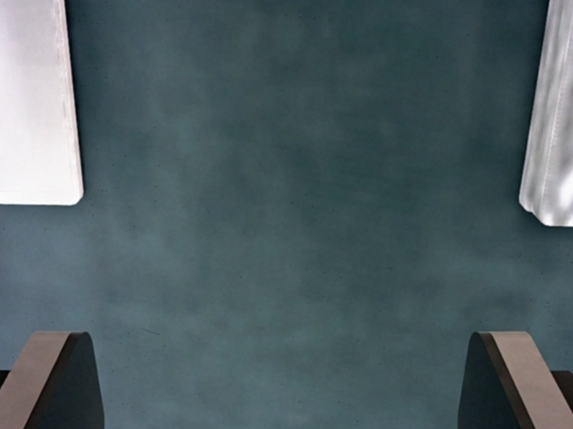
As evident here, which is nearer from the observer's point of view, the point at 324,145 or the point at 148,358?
the point at 324,145

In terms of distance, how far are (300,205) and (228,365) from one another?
6.8 centimetres

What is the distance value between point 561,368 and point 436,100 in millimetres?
112

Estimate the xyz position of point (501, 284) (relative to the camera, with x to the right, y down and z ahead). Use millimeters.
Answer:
(74, 24, 234)

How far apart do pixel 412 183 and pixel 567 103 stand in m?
0.052

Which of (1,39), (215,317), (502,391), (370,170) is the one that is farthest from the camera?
(215,317)

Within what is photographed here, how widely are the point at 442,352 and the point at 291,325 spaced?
56 mm

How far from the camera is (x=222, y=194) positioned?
22.3 cm

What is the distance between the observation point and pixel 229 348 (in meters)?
0.245

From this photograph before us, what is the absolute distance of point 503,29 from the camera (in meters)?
0.203

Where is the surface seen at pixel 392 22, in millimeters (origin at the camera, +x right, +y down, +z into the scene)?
(32, -57, 202)

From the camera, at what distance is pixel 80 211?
22.5 centimetres

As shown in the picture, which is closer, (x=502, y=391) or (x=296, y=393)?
(x=502, y=391)

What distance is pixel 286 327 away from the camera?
0.792 ft

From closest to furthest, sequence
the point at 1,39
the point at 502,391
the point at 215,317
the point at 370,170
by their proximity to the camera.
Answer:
the point at 502,391 → the point at 1,39 → the point at 370,170 → the point at 215,317

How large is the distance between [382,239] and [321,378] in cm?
5.9

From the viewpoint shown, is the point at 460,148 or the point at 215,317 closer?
the point at 460,148

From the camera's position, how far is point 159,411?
0.838 feet

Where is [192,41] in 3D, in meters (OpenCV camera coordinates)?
(-0.028, -0.052, 0.205)

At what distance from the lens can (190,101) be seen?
0.694ft

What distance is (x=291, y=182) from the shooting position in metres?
0.221

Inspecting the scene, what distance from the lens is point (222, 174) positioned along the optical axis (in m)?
0.220

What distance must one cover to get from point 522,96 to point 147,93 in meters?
0.116
